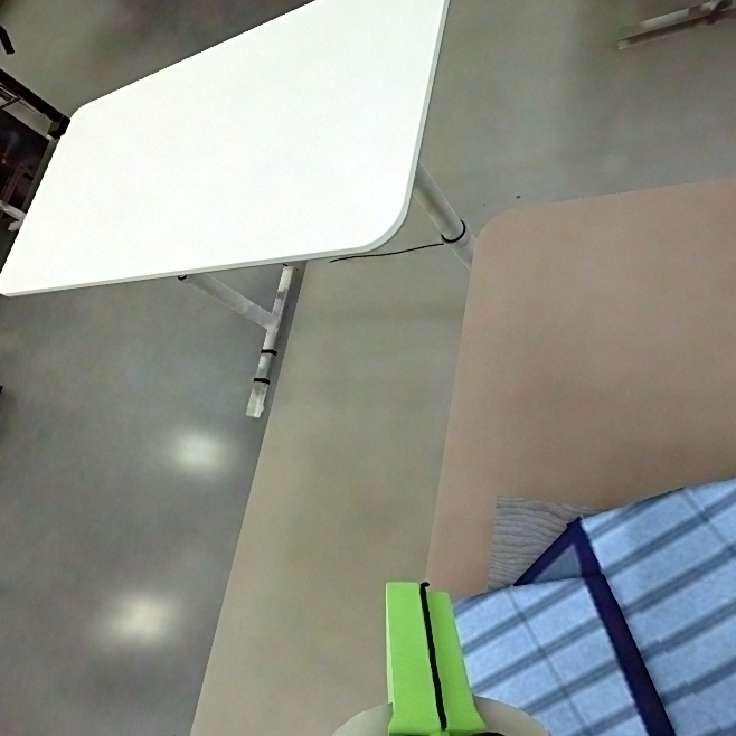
The 3D distance between the board at 521,530 and the spot at 370,544 comes to one thousand two hundred twenty millimetres.
The 3D distance between the spot at 302,717 and the spot at 493,145 comes to one thousand eight hundred eighty-six millimetres.
The 3D distance between the spot at 502,236 and the spot at 313,103 comes to four hundred ninety-three millimetres.
